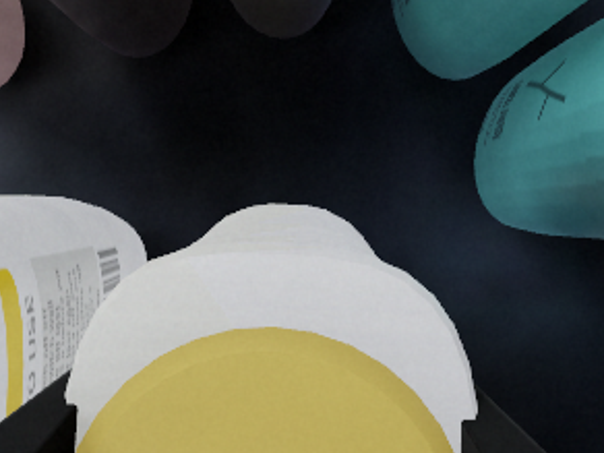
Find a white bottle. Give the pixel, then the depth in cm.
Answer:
[338, 296], 9.4 cm

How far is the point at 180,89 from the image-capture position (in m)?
0.315

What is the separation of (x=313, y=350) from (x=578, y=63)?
0.469ft

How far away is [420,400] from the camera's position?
0.093m

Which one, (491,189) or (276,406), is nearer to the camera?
(276,406)

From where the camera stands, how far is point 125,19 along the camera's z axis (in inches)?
9.51

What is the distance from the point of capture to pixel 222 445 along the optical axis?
0.091m

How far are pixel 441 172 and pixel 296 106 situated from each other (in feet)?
0.185

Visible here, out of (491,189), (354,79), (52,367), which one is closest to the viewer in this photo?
(52,367)

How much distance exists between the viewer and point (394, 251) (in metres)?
0.318

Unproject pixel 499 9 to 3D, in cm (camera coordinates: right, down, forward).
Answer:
(4.6, -5.1, 20.9)

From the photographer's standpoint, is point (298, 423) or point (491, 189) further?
point (491, 189)

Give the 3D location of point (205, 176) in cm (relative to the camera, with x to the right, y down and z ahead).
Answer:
(-3.4, -1.8, 31.6)

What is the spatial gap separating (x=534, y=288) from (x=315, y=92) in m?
0.104

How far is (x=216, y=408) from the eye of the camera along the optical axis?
0.091 meters

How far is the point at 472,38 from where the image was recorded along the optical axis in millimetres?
239

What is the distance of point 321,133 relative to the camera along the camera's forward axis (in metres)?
0.316

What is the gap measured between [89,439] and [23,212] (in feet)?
0.307
